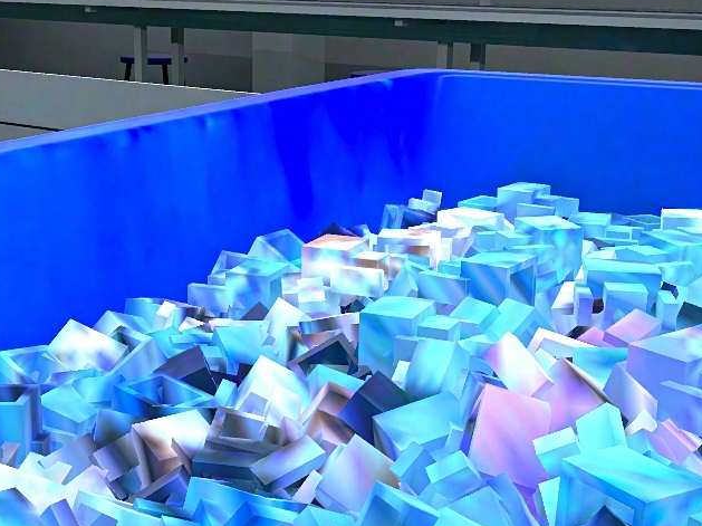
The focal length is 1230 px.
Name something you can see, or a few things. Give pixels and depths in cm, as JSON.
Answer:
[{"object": "lavender block", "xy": [681, 366], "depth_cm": 20.2}, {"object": "glossy block", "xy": [409, 242], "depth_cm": 33.3}]

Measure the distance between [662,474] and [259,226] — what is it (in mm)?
215

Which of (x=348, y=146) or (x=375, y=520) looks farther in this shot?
(x=348, y=146)

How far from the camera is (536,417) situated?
0.21 m

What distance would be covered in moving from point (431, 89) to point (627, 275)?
0.664 feet

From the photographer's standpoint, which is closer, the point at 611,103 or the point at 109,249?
the point at 109,249

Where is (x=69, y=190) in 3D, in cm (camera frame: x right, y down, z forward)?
(-6.8, -1.8, 29.4)

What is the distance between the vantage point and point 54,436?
251 millimetres

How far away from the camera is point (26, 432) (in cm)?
23.4

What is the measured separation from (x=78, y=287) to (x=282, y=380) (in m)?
0.07

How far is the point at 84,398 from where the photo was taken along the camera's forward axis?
0.26 m

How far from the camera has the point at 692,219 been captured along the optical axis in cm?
33.9

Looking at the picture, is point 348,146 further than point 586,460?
Yes

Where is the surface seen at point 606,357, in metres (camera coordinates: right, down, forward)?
(0.048, 0.018, 0.233)

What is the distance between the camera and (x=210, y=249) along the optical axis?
35.3 centimetres

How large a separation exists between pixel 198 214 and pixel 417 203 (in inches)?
4.97

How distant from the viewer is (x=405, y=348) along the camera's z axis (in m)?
0.26

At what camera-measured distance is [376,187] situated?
1.450 feet
